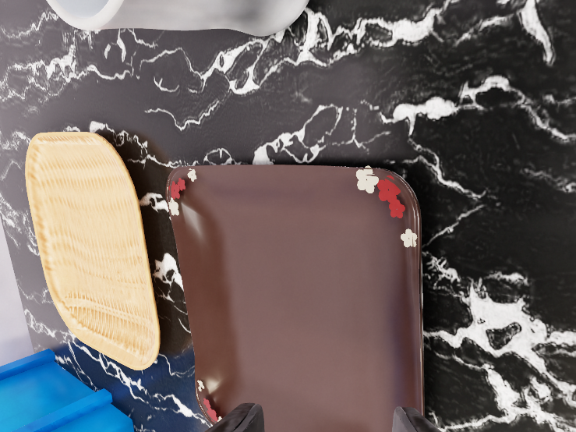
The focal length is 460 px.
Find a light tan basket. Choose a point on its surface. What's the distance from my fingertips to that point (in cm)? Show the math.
Where the fingertips would meet: at (324, 397), depth: about 11.9 cm
Light tan basket: at (110, 277), depth: about 41.4 cm
Ahead = object depth - fingertip depth = 41.4 - 11.9 = 29.5 cm
Right of the fingertips: about -20.3 cm
Down from the fingertips: about -1.3 cm
Total distance = sqrt(ahead^2 + right^2 + down^2) = sqrt(29.5^2 + (-20.3)^2 + (-1.3)^2) = 35.8 cm
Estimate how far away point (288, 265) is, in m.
0.269
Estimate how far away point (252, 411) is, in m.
0.113
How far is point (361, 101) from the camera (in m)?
0.217
